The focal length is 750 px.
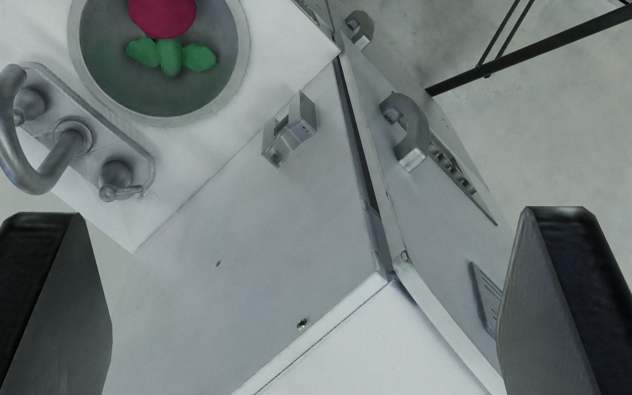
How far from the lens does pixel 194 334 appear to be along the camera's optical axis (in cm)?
48.7

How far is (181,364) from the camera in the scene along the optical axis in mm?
469

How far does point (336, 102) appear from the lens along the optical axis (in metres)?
0.603

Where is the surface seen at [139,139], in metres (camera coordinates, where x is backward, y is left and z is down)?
(-0.731, 0.171, -0.056)

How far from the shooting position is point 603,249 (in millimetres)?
70

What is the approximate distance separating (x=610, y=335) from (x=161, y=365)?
0.462 meters

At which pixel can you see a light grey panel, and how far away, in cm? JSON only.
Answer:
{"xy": [434, 192], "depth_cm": 54.5}

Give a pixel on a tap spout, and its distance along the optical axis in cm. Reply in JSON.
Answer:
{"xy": [68, 150], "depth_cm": 66.2}

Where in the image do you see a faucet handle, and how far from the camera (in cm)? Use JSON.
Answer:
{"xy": [111, 184], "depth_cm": 68.9}

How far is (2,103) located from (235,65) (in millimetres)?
218

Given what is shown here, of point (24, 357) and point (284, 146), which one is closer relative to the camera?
point (24, 357)

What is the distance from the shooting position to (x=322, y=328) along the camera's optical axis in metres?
0.373

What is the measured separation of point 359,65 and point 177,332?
313 millimetres

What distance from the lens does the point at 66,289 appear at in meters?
0.072

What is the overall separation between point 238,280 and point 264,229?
47 millimetres

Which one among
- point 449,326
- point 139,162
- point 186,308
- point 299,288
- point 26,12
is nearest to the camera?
point 449,326

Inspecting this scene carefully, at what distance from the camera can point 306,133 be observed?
59.0cm

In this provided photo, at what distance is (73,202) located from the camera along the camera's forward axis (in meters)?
0.756

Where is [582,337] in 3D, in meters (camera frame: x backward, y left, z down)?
(-0.062, -0.022, 0.012)

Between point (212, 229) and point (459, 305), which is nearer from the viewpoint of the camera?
point (459, 305)
